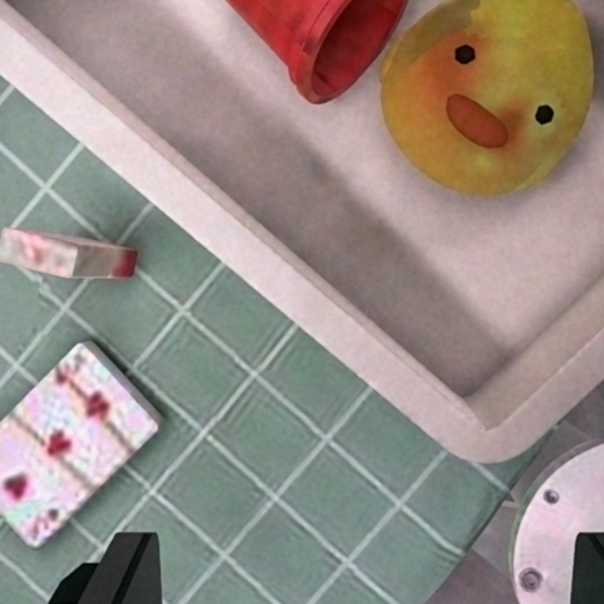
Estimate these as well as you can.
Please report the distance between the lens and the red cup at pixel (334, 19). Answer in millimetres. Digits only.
111
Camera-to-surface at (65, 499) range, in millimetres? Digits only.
338
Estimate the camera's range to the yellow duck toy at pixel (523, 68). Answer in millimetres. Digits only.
101
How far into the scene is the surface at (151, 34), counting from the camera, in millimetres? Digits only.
142
